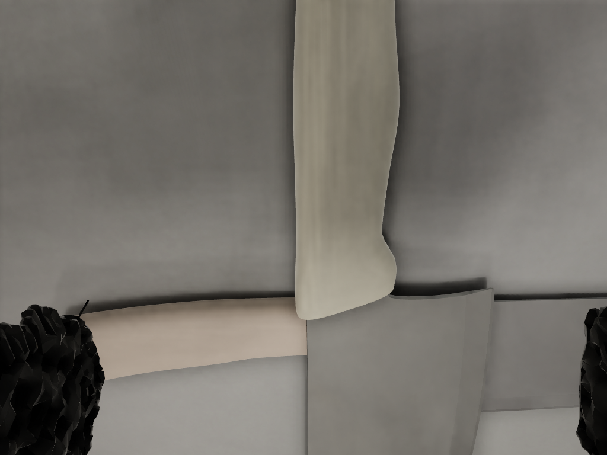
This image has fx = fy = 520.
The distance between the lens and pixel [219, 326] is 17.0 cm.
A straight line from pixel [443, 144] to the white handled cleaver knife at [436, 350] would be 7.0 cm long.
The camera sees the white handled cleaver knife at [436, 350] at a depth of 17.8 cm.
